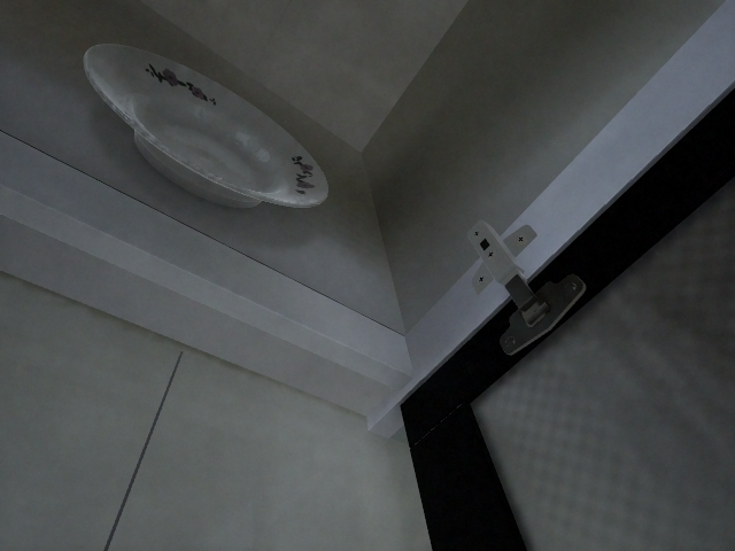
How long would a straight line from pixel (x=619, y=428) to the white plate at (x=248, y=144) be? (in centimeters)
Approx. 38.9 centimetres.
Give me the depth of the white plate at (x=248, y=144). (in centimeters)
Approx. 43.2 centimetres.
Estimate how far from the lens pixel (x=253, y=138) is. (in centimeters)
Approx. 43.3 centimetres.
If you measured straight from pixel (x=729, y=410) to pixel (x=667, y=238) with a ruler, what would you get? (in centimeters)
Approx. 9.0 centimetres.
